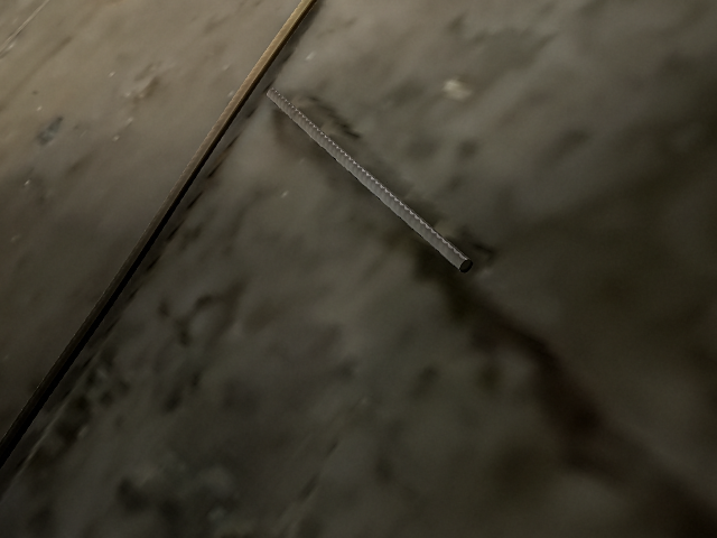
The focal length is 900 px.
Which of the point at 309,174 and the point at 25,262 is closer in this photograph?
the point at 309,174

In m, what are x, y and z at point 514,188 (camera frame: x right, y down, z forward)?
(0.120, -0.061, 0.688)

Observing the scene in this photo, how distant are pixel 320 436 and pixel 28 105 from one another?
2.378 feet

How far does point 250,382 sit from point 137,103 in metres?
0.456

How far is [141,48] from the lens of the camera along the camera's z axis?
3.597 ft

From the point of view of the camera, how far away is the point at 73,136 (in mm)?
1053

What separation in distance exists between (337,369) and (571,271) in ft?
0.608

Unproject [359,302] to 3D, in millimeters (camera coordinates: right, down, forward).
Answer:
(0, 26, 699)

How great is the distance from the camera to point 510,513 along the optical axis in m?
0.533

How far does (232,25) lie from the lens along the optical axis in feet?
3.370

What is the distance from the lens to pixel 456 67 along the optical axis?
0.804 meters

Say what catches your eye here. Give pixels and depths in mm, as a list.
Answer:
- dark rod (82, 335): 810 mm
- thin ribbed rod (453, 253): 658 mm

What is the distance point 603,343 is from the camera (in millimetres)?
571

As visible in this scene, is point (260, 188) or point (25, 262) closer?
point (260, 188)

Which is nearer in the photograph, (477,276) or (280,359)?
(477,276)

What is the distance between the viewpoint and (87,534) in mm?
691

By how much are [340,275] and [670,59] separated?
30.6 centimetres

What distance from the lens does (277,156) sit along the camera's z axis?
856mm
